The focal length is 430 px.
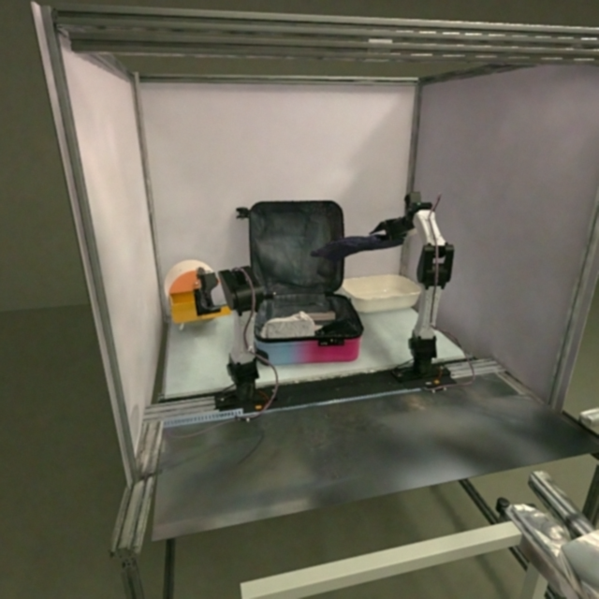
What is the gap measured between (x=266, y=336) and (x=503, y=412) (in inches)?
32.73

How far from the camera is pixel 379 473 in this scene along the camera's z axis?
109.8 cm

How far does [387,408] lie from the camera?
4.417 ft

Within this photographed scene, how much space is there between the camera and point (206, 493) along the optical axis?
1.040 metres

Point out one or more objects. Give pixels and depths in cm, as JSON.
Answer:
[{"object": "white basin", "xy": [398, 288], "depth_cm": 225.3}, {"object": "purple clothing", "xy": [338, 252], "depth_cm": 184.5}]

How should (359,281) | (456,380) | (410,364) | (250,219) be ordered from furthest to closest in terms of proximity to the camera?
(359,281) → (250,219) → (410,364) → (456,380)

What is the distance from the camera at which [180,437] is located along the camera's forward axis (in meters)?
1.228

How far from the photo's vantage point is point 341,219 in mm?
1898

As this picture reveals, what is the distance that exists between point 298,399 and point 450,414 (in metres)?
0.470

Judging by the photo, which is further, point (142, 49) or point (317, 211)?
point (317, 211)

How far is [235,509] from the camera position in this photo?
3.271ft

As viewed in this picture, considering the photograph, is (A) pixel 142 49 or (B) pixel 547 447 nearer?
(A) pixel 142 49

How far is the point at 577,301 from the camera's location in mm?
1206

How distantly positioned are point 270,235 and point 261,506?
4.005 feet

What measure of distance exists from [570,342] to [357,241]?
77.0 centimetres

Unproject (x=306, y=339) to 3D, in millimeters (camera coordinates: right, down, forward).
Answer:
(25, 140, 1530)

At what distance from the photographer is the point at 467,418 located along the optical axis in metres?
1.297

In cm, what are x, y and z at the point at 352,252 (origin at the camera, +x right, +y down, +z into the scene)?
(22.4, -20.1, 184.3)
